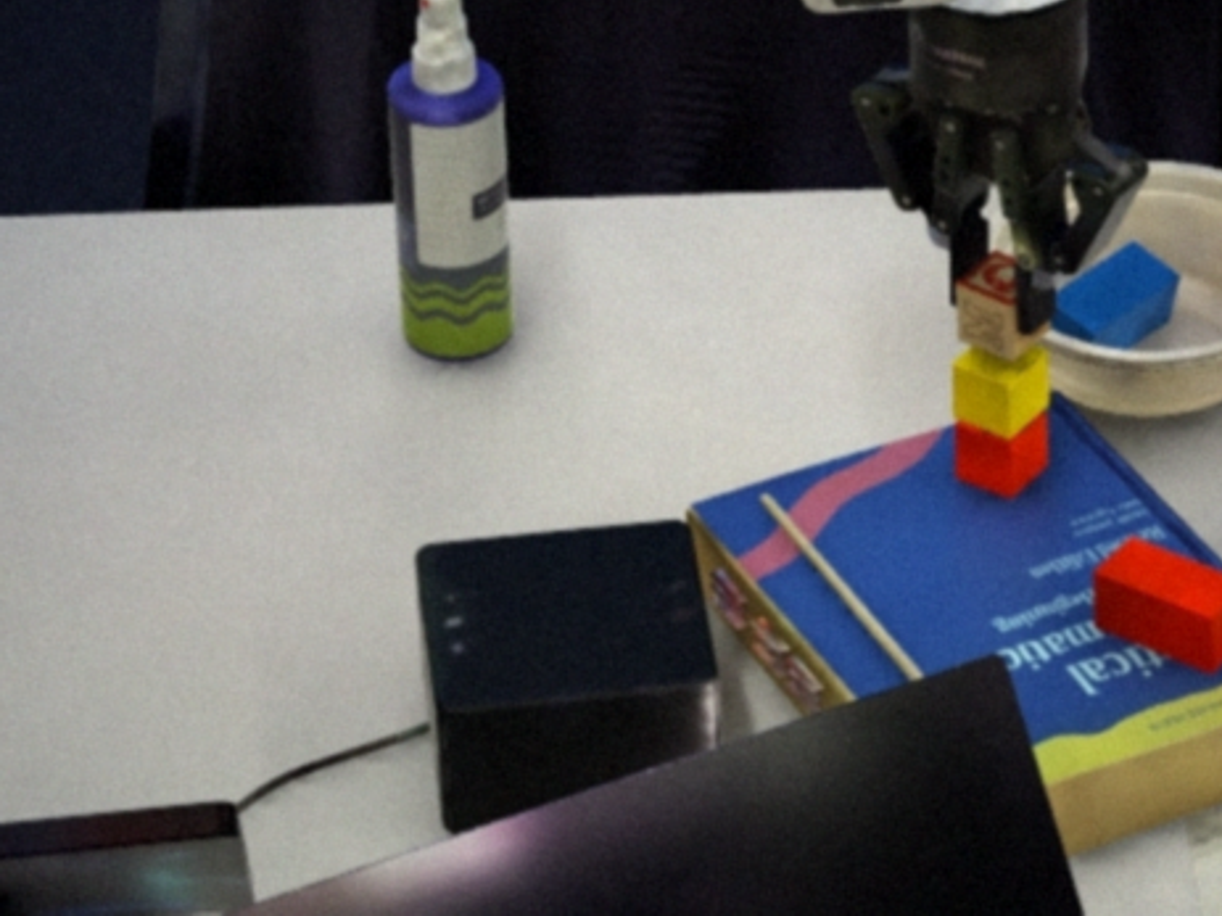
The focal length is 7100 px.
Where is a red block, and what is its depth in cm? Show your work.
Pixel: (1170, 619)
Edges: (1153, 649), (1188, 560)
Apparent span = √((1188 − 1153)² + (649 − 560)²) = 96 px
True span ≈ 4.0 cm
Distance from the camera = focal length × true span / apparent span = 7100 × 4.0 / 96 = 295.8 cm
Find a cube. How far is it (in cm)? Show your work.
Pixel: (996, 336)
Edges: (966, 274), (1028, 348)
Apparent span = √((1028 − 966)² + (348 − 274)²) = 97 px
True span ≈ 4.1 cm
Distance from the camera = focal length × true span / apparent span = 7100 × 4.1 / 97 = 300.1 cm
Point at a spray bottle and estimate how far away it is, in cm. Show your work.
Pixel: (434, 138)
Edges: (396, 214), (508, 208)
Apparent span = √((508 − 396)² + (214 − 208)²) = 112 px
True span ≈ 5.0 cm
Distance from the camera = focal length × true span / apparent span = 7100 × 5.0 / 112 = 317.0 cm
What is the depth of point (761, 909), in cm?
269.6
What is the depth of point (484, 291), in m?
3.195
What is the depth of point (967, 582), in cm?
301.0
